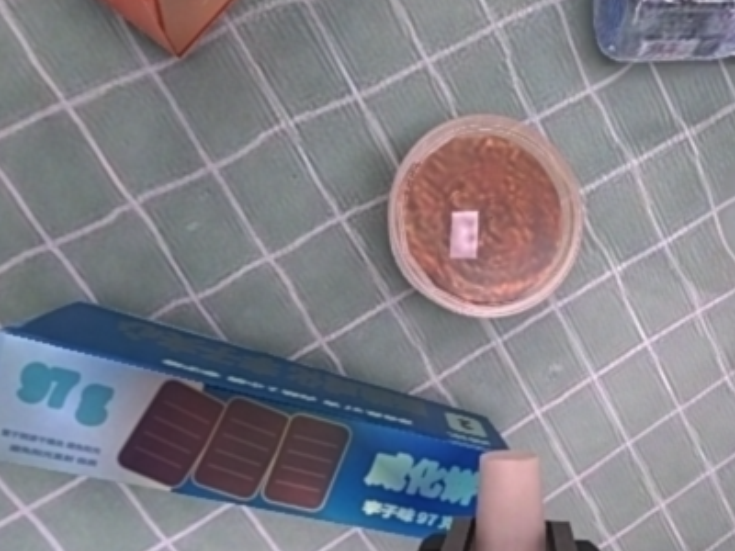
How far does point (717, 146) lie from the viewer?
0.954 ft

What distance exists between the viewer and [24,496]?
290 mm

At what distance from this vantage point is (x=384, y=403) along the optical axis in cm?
26.6

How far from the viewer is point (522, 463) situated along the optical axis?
126mm

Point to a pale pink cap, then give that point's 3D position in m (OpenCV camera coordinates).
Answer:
[517, 471], at (0.040, 0.049, 0.126)

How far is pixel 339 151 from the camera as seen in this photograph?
29.1cm

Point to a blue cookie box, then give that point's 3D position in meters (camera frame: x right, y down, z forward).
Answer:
(377, 463), at (0.011, 0.086, 0.241)

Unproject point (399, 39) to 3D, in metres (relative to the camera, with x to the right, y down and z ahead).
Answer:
(0.028, -0.111, 0.296)

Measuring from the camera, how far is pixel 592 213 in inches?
11.35

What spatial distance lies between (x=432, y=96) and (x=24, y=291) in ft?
0.679

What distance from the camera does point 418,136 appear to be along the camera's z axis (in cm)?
29.4

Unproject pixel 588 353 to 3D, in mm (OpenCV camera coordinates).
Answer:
(132, 45, 287)

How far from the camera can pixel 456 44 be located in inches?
11.55
